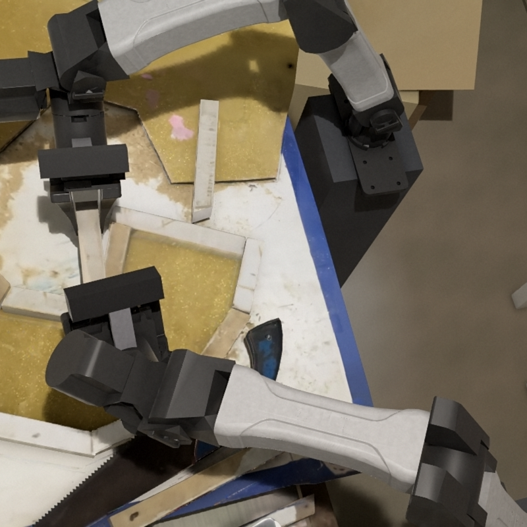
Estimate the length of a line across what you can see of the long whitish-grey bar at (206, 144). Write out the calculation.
Actual span: about 16.6 cm
Endpoints: (201, 219), (209, 100)
Span in pixels = sqrt((209 - 201)^2 + (219 - 100)^2) = 119 px
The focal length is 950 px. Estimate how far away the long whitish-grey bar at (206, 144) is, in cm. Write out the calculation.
Distance = focal length * actual span / span in pixels = 950 * 16.6 / 119 = 132.5 cm
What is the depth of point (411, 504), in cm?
82.4
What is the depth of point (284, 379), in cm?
121.8
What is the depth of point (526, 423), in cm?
201.2
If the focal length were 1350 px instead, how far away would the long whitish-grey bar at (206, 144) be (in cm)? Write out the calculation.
Distance = focal length * actual span / span in pixels = 1350 * 16.6 / 119 = 188.3 cm
